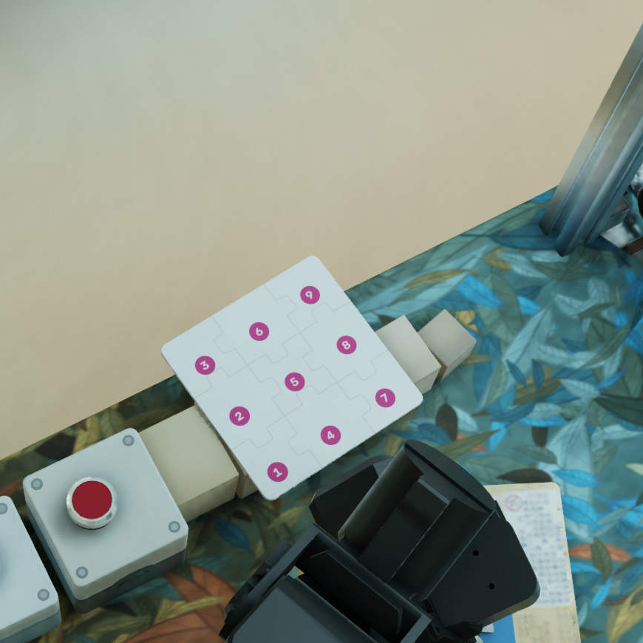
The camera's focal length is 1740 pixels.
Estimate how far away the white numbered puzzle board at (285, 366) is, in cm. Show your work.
Real size: about 11.9 cm
Opposite edges: (238, 299), (346, 452)
Size in pixels = sqrt((346 - 238)^2 + (452 - 299)^2) = 187 px
Depth = focal length * real size / size in pixels = 1740 * 11.9 / 187 = 110.7 cm
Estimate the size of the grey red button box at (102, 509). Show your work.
Real size: about 9.3 cm
Opposite edges: (74, 453), (140, 585)
Size in pixels = sqrt((140 - 74)^2 + (585 - 453)^2) = 148 px
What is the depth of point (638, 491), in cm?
112.1
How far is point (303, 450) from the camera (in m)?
1.055
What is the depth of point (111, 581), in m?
1.018
